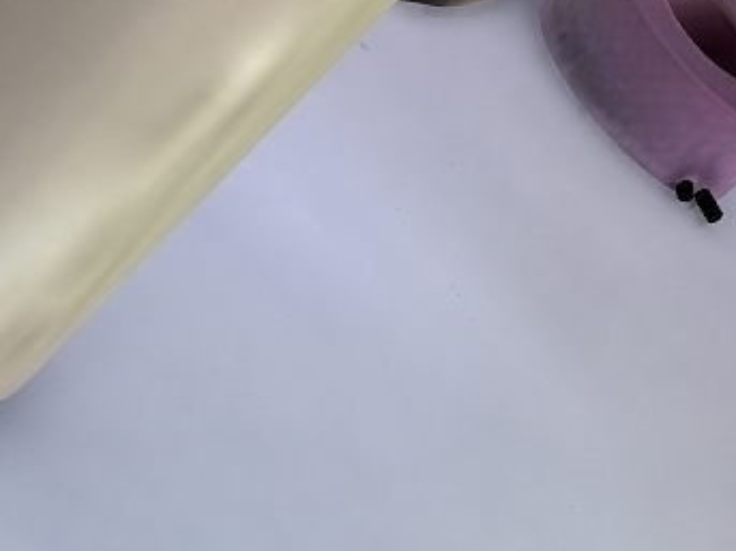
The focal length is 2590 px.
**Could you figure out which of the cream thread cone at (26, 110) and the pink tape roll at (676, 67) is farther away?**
the pink tape roll

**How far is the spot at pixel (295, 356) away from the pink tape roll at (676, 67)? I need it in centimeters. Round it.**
24 cm

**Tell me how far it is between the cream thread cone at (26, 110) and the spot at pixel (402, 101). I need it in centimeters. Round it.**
28 cm

